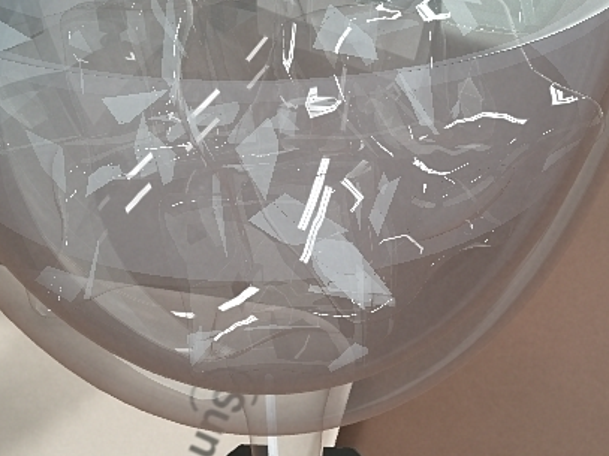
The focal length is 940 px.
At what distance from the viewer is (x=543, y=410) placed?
32.2 cm

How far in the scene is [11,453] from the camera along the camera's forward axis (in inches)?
12.21

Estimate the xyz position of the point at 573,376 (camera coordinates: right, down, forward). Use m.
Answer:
(0.097, 0.054, 0.334)

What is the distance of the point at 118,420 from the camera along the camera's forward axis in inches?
12.59

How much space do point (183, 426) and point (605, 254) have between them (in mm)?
190

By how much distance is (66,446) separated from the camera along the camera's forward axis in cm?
31.2

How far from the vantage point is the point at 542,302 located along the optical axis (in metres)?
0.366

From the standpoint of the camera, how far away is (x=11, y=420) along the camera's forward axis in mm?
321

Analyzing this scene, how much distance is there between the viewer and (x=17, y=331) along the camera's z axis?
357 mm

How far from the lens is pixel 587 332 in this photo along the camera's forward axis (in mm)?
352

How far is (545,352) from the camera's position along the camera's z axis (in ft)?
1.129

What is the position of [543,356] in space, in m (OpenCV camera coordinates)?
(0.089, 0.048, 0.342)

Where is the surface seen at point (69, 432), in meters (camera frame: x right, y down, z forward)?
(-0.077, 0.068, 0.316)
